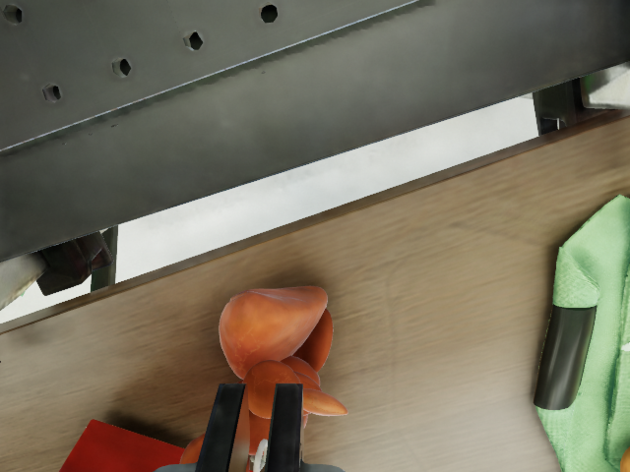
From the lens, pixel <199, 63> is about 16.3 centimeters away.
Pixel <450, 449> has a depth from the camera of 23.8 centimeters.
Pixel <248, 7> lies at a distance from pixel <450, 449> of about 20.8 centimeters.
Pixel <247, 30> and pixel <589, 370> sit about 19.6 centimeters from each other.
